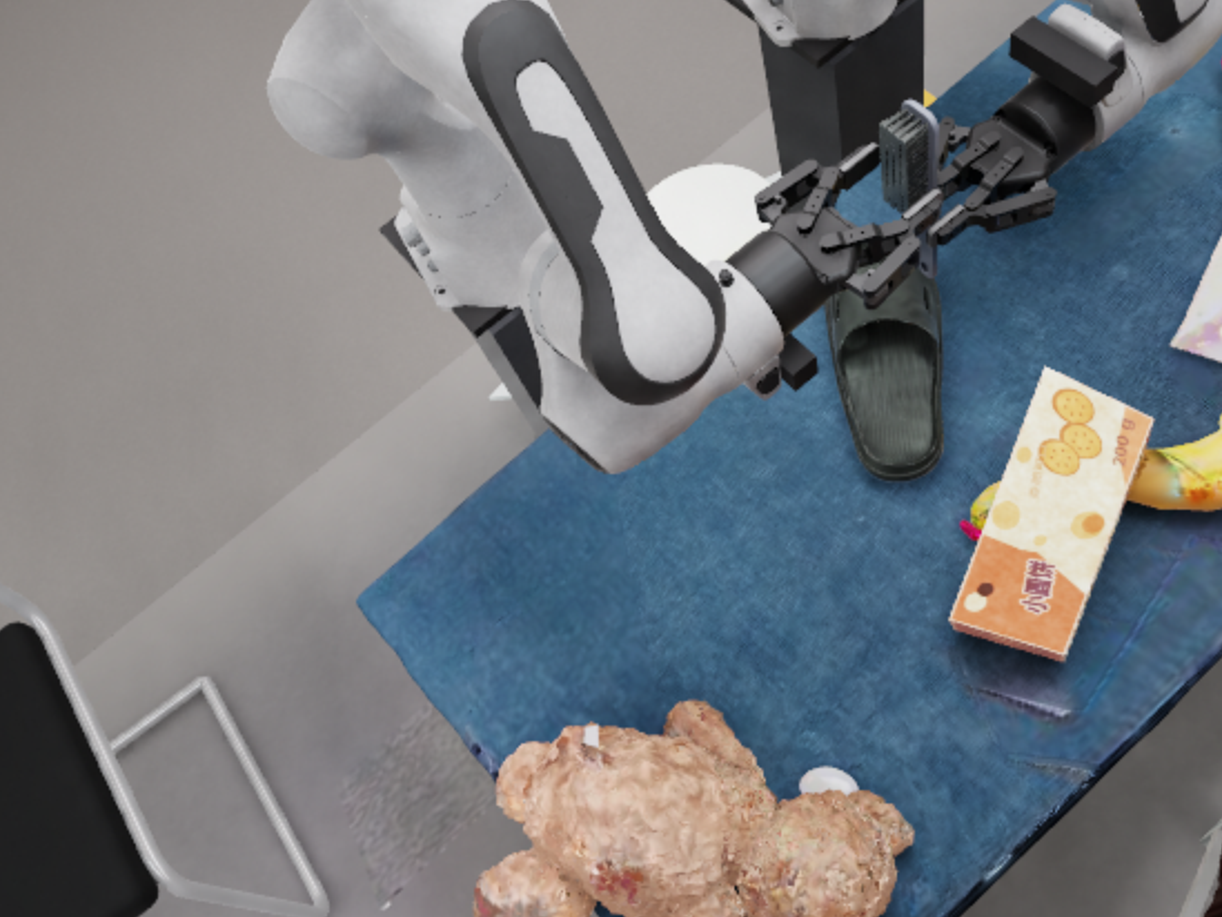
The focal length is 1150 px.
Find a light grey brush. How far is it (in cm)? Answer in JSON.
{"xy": [918, 145], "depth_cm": 86.8}
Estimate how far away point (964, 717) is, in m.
0.992
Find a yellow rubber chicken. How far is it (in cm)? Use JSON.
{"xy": [1171, 484], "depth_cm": 99.0}
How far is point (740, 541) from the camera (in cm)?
109.8
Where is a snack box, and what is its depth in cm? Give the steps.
Location: (1045, 597)
Edge pixels: (1004, 645), (1100, 394)
Span in pixels = √((1100 - 1004)² + (645 - 394)²) = 269 px
Actual span ≈ 22.6 cm
Depth = focal length · actual span / span in pixels = 1150 · 22.6 / 269 = 96.6 cm
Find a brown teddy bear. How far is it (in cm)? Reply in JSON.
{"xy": [673, 846], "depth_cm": 86.4}
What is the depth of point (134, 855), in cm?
137.9
